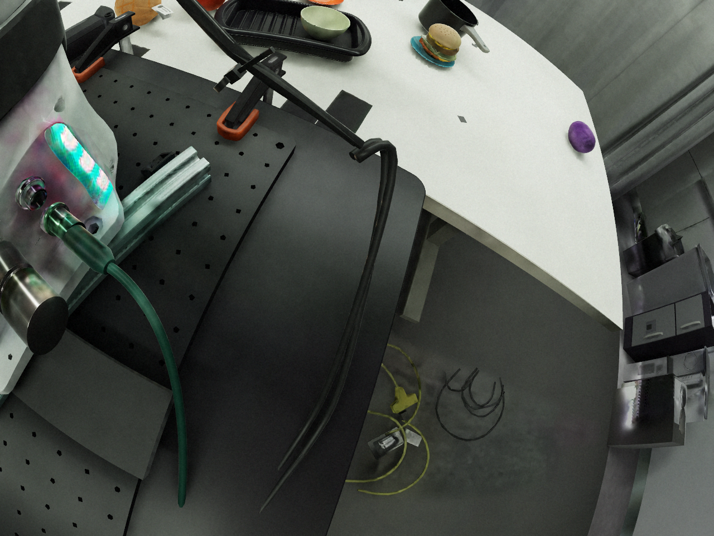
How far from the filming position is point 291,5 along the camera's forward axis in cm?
43.6

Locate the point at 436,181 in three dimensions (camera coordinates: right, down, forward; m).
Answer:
(0.106, -0.115, 0.423)

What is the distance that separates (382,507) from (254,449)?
102.9cm

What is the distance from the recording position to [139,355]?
0.185m

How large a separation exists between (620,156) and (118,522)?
7.869ft

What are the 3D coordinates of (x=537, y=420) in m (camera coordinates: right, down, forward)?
(0.839, 0.709, 1.261)

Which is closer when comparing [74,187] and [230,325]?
[74,187]

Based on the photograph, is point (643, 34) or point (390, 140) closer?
point (390, 140)

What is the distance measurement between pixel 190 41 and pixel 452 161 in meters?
0.438

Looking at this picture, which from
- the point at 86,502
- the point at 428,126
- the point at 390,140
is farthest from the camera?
the point at 428,126

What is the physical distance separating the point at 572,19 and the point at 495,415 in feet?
6.064

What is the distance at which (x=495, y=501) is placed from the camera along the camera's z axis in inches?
41.94

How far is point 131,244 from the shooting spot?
0.196m

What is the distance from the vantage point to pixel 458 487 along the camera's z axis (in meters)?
1.042

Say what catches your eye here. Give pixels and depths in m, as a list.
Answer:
- pale green bowl (330, 19): 0.448 m
- purple egg-shaped toy (578, 129): 0.604 m
- toy hamburger (439, 47): 0.506 m

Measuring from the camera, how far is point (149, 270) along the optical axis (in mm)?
205

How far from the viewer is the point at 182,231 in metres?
0.222

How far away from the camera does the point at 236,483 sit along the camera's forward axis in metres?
0.188
